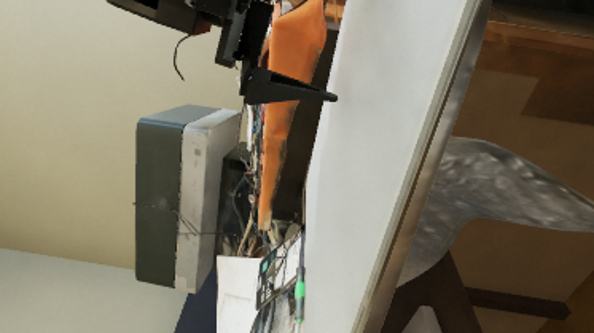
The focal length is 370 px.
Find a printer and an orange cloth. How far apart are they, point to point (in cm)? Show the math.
Printer: at (199, 136), depth ≈ 85.8 cm
Orange cloth: at (304, 37), depth ≈ 52.1 cm
Gap in the image plane ≈ 23.5 cm
Depth gap = 85.8 - 52.1 = 33.7 cm
Distance = √(gap in the image plane² + depth gap²) = √(23.5² + 33.7²) = 41.1 cm
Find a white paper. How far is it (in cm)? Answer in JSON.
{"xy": [234, 278], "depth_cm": 87.4}
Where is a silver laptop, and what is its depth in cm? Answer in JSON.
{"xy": [387, 174], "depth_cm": 14.8}
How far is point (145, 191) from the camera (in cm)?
93.0
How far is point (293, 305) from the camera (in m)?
0.59
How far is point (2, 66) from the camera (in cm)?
152.5
